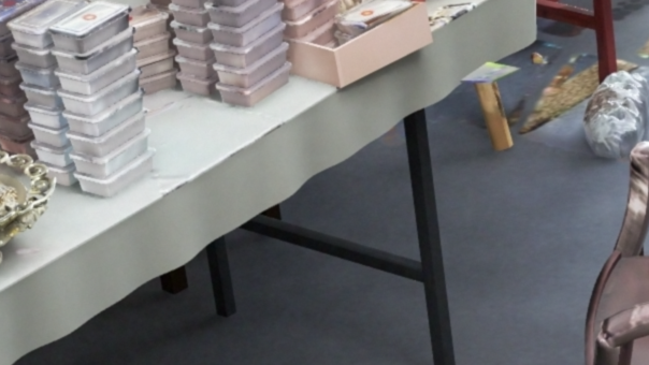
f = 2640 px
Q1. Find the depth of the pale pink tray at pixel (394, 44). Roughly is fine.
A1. Roughly 13 feet

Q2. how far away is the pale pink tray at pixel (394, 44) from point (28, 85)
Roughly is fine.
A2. Roughly 2 feet

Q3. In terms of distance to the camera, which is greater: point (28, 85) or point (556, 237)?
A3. Point (556, 237)

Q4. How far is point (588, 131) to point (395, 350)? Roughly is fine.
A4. Roughly 3 feet

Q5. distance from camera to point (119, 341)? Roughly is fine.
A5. Roughly 16 feet

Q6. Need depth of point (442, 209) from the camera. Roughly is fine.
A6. Roughly 17 feet

